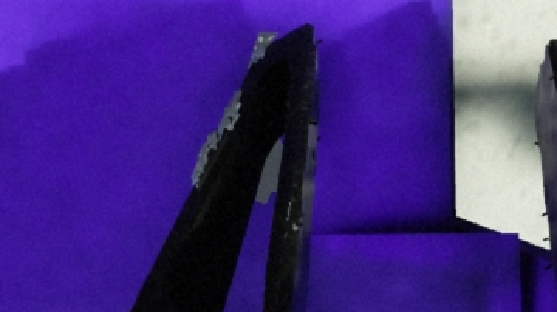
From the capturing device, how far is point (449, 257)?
133 mm

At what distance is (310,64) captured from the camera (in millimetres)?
108

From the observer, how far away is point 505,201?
0.202m

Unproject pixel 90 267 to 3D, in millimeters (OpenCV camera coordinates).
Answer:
(-30, 18, 143)

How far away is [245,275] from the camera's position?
0.466 feet

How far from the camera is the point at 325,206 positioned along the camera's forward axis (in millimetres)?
140

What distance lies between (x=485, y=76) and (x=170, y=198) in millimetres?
83

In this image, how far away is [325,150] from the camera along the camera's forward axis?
0.138 meters

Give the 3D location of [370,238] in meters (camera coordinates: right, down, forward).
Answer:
(0.015, 0.013, 0.137)

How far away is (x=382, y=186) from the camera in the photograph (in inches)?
5.49

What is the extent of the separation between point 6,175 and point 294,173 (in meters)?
0.065

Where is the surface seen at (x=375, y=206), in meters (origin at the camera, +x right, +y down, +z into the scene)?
(0.016, 0.008, 0.140)

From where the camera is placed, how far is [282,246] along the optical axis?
3.28 inches

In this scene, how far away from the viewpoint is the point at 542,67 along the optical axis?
0.112m

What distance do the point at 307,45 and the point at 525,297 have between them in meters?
0.057
